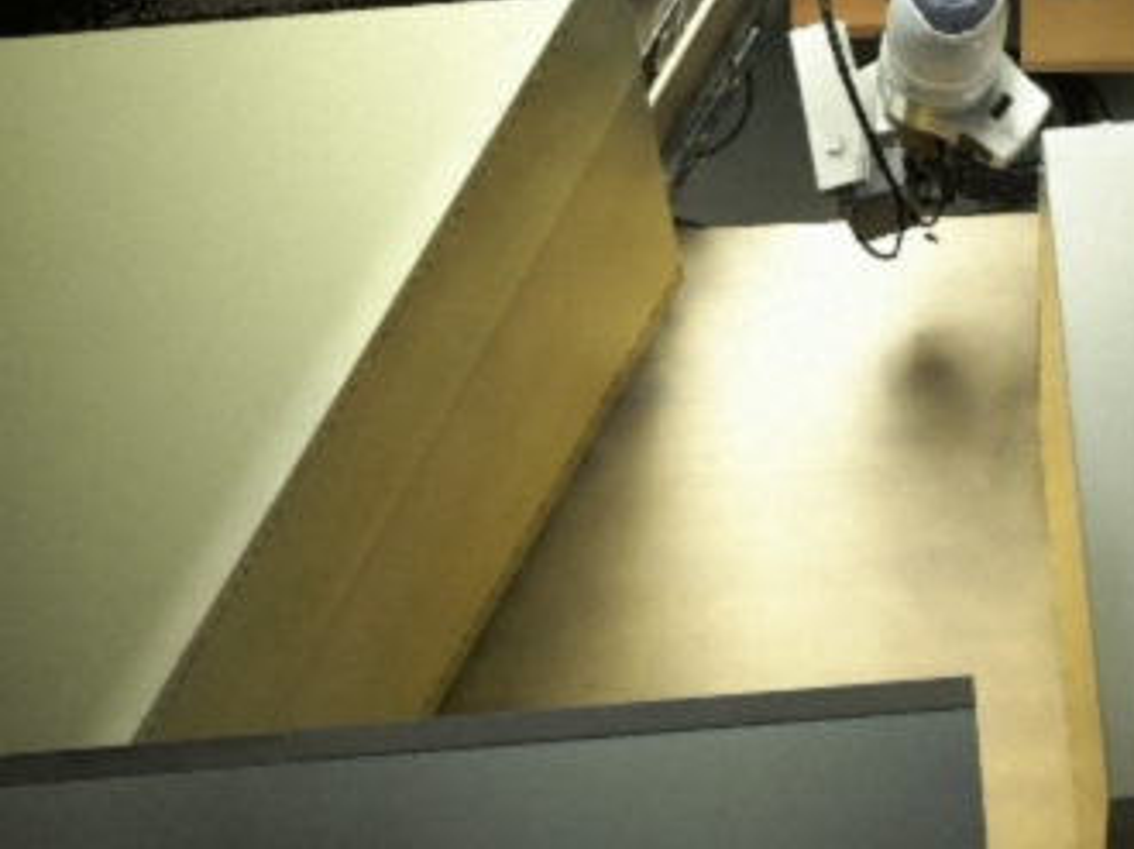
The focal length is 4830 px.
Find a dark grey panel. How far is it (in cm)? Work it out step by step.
Location: (647, 720)
Edges: (295, 746), (975, 691)
Apparent size = sqrt((975 - 295)^2 + (746 - 691)^2) = 682 px
Physical size ≈ 37.5 cm
Distance from the camera = focal length * physical size / apparent size = 4830 * 37.5 / 682 = 265.6 cm
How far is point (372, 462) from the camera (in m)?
3.345
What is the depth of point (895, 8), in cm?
349.1
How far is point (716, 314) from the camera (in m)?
3.999
